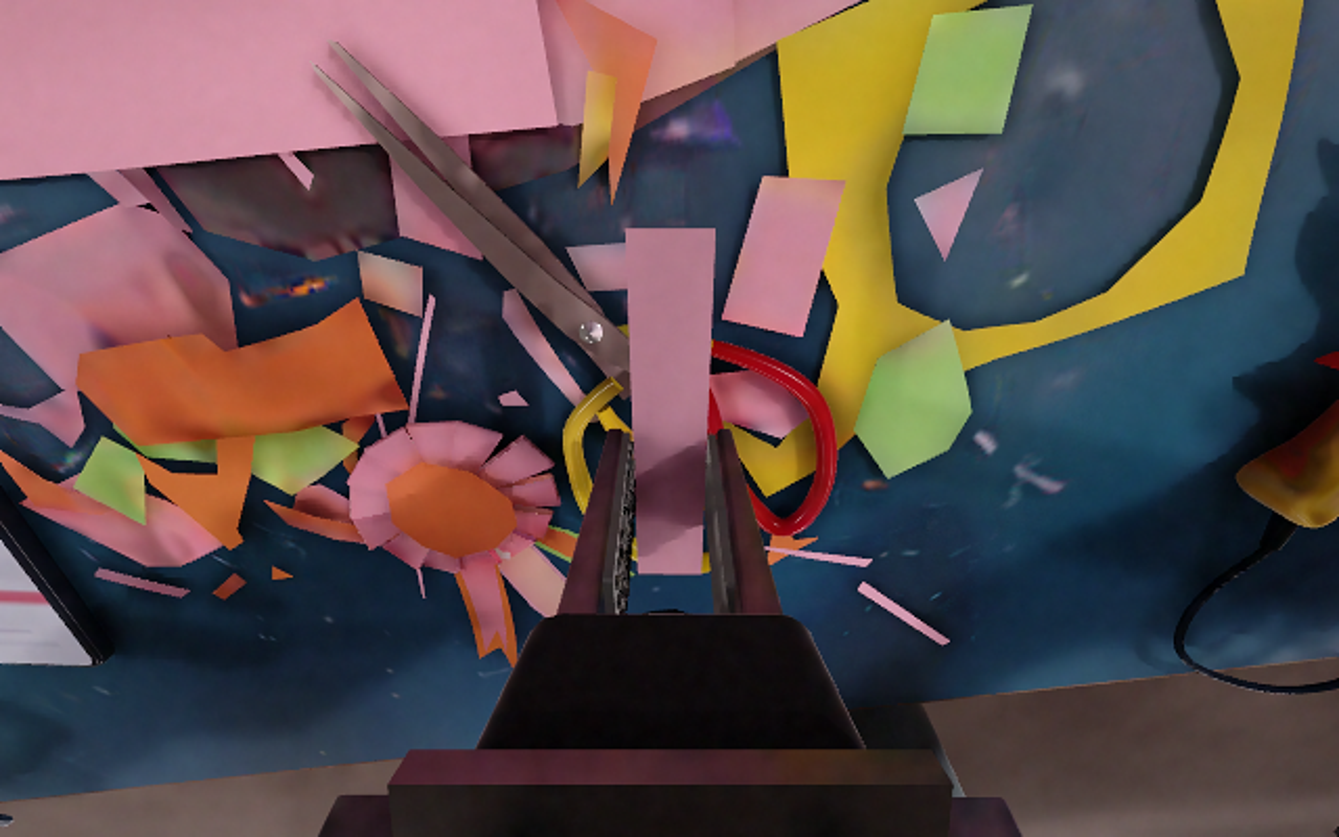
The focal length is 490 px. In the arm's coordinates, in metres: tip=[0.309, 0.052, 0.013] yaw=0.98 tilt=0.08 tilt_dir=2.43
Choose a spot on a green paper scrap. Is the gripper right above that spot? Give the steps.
Green paper scrap: pixel (900, 421)
Going straight down, the gripper lands at: (668, 391)
Gap right in the picture ≈ 0.090 m
Gap up in the picture ≈ -0.013 m
Picture right, in the arm's axes = (cos(yaw), sin(yaw)) = (cos(0.98), sin(0.98)) = (0.557, 0.830)
Picture up, in the arm's axes = (-sin(yaw), cos(yaw)) = (-0.830, 0.557)
Move = gap right * picture right + gap up * picture up = 0.090 * (0.557, 0.830) + (-0.013) * (-0.830, 0.557) = (0.061, 0.067) m
New position = tip + move = (0.309, 0.052) + (0.061, 0.067) = (0.370, 0.119) m
Length of the move = sqrt(0.061^2 + 0.067^2) = 0.091 m
Lined up (within 0.02 m)? 0.091 >= 0.02, so no
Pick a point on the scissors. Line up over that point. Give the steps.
Scissors: pixel (574, 319)
Going straight down, the gripper lands at: (668, 391)
Gap right in the picture ≈ -0.032 m
Gap up in the picture ≈ 0.029 m
Picture right, in the arm's axes = (cos(yaw), sin(yaw)) = (cos(0.98), sin(0.98)) = (0.557, 0.830)
Picture up, in the arm's axes = (-sin(yaw), cos(yaw)) = (-0.830, 0.557)
Move = gap right * picture right + gap up * picture up = -0.032 * (0.557, 0.830) + 0.029 * (-0.830, 0.557) = (-0.042, -0.010) m
New position = tip + move = (0.309, 0.052) + (-0.042, -0.010) = (0.267, 0.042) m
Length of the move = sqrt((-0.042)^2 + (-0.010)^2) = 0.043 m
Lined up before the move (within 0.02 m)? 0.043 >= 0.02, so no
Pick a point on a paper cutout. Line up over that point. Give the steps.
Paper cutout: pixel (883, 59)
Going straight down, the gripper lands at: (668, 391)
Gap right in the picture ≈ 0.059 m
Gap up in the picture ≈ 0.100 m
Picture right, in the arm's axes = (cos(yaw), sin(yaw)) = (cos(0.98), sin(0.98)) = (0.557, 0.830)
Picture up, in the arm's axes = (-sin(yaw), cos(yaw)) = (-0.830, 0.557)
Move = gap right * picture right + gap up * picture up = 0.059 * (0.557, 0.830) + 0.100 * (-0.830, 0.557) = (-0.050, 0.105) m
New position = tip + move = (0.309, 0.052) + (-0.050, 0.105) = (0.259, 0.157) m
Length of the move = sqrt((-0.050)^2 + 0.105^2) = 0.116 m
Lined up before the move (within 0.02 m)? 0.116 >= 0.02, so no
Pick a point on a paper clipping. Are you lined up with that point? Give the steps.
Paper clipping: pixel (145, 394)
Going straight down, the gripper lands at: (668, 391)
Gap right in the picture ≈ -0.187 m
Gap up in the picture ≈ 0.002 m
Picture right, in the arm's axes = (cos(yaw), sin(yaw)) = (cos(0.98), sin(0.98)) = (0.557, 0.830)
Picture up, in the arm's axes = (-sin(yaw), cos(yaw)) = (-0.830, 0.557)
Move = gap right * picture right + gap up * picture up = -0.187 * (0.557, 0.830) + 0.002 * (-0.830, 0.557) = (-0.106, -0.154) m
New position = tip + move = (0.309, 0.052) + (-0.106, -0.154) = (0.203, -0.102) m
Length of the move = sqrt((-0.106)^2 + (-0.154)^2) = 0.187 m
Lined up (within 0.02 m)? 0.187 >= 0.02, so no
